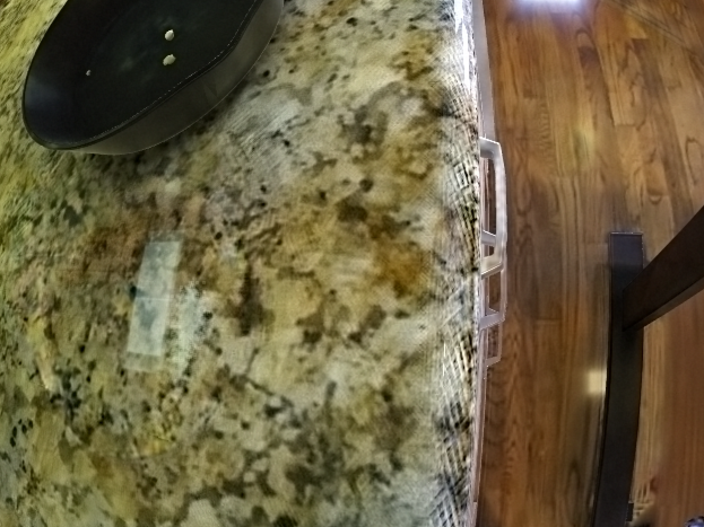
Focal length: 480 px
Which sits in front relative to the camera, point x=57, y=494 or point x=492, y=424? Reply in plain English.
Point x=57, y=494 is in front.
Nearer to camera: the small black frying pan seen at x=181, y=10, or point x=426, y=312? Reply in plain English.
Point x=426, y=312, it seems.
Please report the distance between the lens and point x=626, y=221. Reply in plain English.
Approximately 0.980 metres.
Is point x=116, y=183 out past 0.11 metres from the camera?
Yes
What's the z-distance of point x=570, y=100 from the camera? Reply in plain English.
Estimated at 1.105 metres.
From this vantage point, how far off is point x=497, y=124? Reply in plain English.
Point x=497, y=124 sits about 1.146 metres away.
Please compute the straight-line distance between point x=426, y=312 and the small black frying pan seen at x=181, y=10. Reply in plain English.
They're about 0.203 metres apart.
